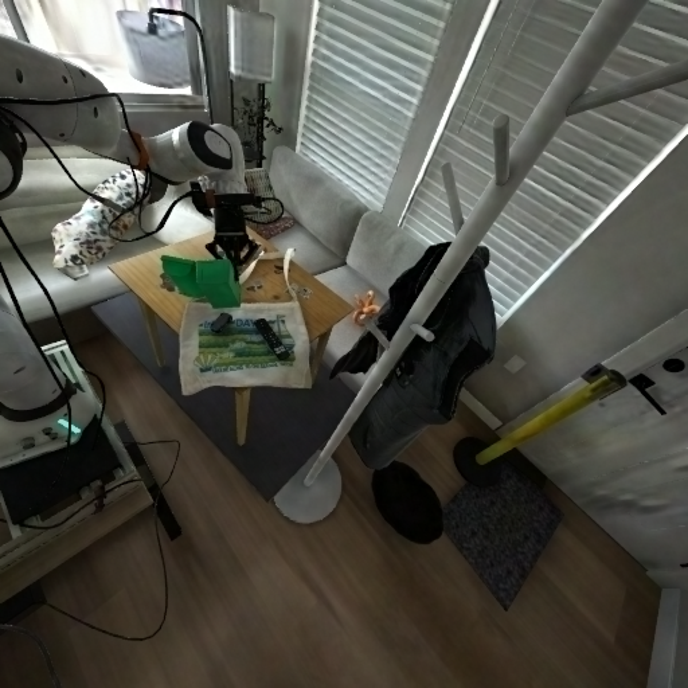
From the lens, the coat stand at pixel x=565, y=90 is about 0.35 m away.
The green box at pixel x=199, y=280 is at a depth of 0.71 m.
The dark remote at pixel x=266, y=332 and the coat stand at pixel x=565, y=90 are 0.77 m apart.
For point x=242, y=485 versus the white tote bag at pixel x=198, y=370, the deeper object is point x=242, y=485.
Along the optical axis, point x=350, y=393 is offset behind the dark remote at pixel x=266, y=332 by 0.59 m.
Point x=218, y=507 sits 1.43 m from the camera.
